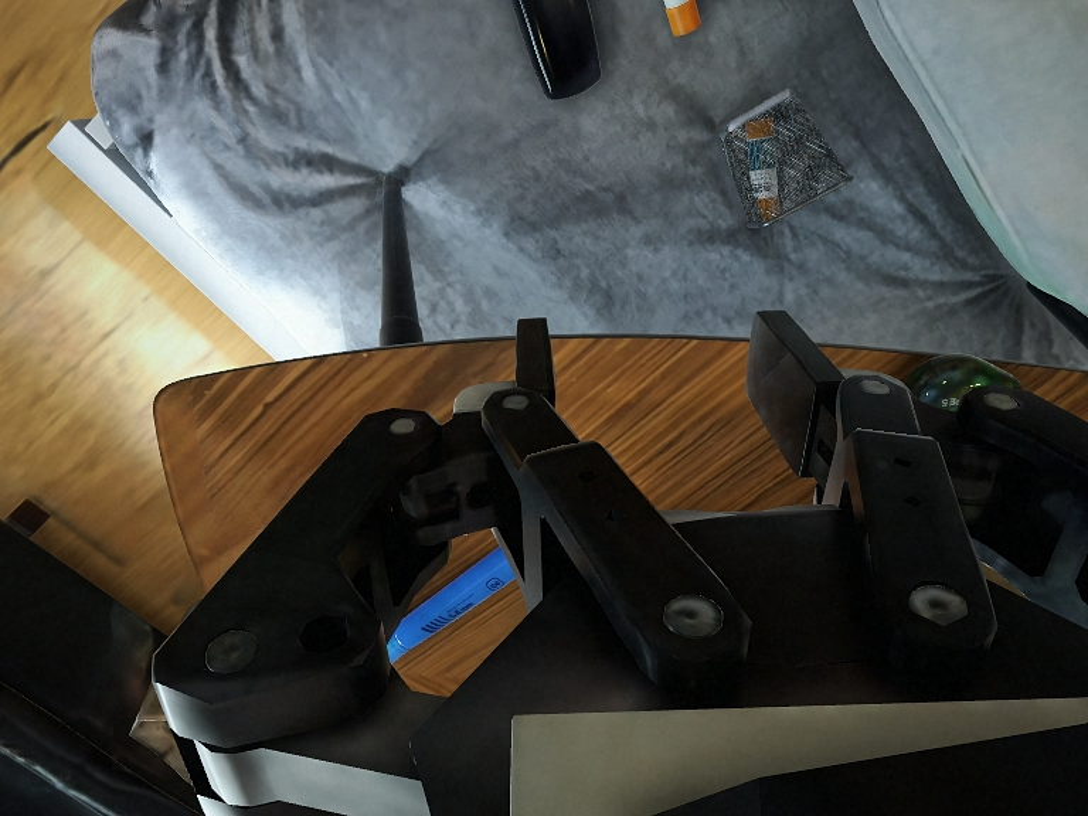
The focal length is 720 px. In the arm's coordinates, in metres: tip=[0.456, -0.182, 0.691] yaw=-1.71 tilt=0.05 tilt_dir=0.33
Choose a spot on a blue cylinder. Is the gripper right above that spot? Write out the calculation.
Blue cylinder: pixel (458, 594)
Spot straight below the gripper: (555, 115)
Error right in the image ~ -0.069 m
Error up in the image ~ -0.187 m
Image right, in the arm's axes = (cos(yaw), sin(yaw)) = (cos(-1.71), sin(-1.71)) = (-0.139, -0.990)
Image up, in the arm's axes = (-sin(yaw), cos(yaw)) = (0.990, -0.139)
Move = error right * image right + error up * image up = -0.069 * (-0.139, -0.990) + (-0.187) * (0.990, -0.139) = (-0.176, 0.094) m
New position = tip + move = (0.456, -0.182) + (-0.176, 0.094) = (0.280, -0.088) m
Distance to move = sqrt((-0.176)**2 + 0.094**2) = 0.200 m
Lined up (within 0.02 m)? 0.200 >= 0.02, so no
